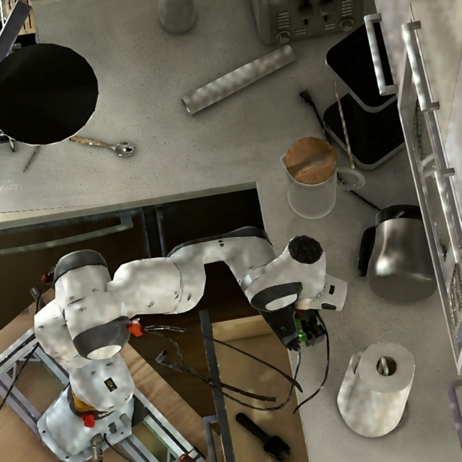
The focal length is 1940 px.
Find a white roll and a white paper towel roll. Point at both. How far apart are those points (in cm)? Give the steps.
White roll: pixel (267, 61), depth ≈ 448.4 cm
White paper towel roll: pixel (362, 385), depth ≈ 392.5 cm
Offset in the image plane ≈ 72.2 cm
Depth offset = 448.4 − 392.5 = 55.9 cm
Straight-line distance = √(offset in the image plane² + depth offset²) = √(72.2² + 55.9²) = 91.3 cm
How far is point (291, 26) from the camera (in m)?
4.480
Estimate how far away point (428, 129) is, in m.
3.610
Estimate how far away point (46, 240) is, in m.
4.568
